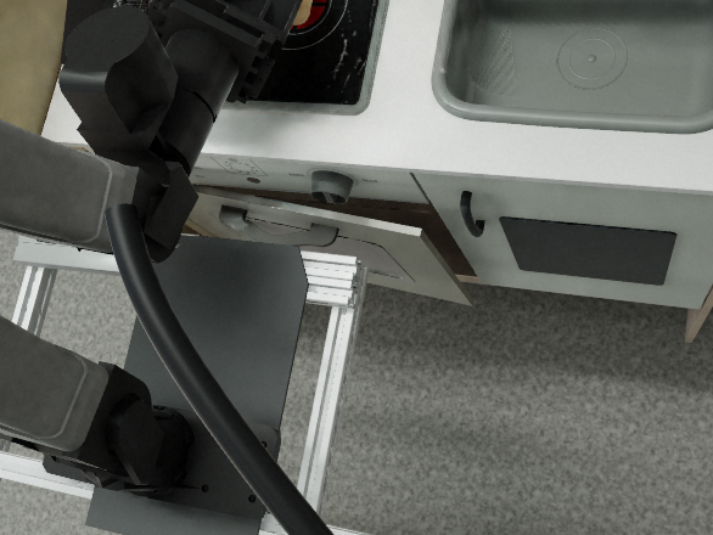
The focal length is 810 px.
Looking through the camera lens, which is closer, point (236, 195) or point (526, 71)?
point (526, 71)

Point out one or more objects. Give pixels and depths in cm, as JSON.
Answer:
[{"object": "stove knob", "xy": [340, 189], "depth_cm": 73.2}]

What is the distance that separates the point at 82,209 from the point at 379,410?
0.902 m

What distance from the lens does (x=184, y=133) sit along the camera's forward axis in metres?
0.568

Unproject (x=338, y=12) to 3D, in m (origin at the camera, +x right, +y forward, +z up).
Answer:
(-0.016, 0.717, 0.226)

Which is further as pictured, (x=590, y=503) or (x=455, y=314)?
(x=455, y=314)

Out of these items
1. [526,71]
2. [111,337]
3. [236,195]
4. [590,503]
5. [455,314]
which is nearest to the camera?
[526,71]

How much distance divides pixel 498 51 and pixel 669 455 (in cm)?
72.1

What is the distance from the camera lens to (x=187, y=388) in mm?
279

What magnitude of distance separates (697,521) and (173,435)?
84.8 centimetres

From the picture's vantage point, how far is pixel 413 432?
1292mm

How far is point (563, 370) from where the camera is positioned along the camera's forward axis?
1.248 metres

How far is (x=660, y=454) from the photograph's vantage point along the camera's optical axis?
1.179 m

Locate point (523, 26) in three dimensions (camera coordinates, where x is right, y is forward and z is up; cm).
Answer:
(15.2, 73.5, 22.0)

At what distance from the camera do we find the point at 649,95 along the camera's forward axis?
26.98 inches

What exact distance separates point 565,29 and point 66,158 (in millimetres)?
462

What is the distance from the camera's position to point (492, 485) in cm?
123.6

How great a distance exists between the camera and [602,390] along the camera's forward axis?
122.4 cm
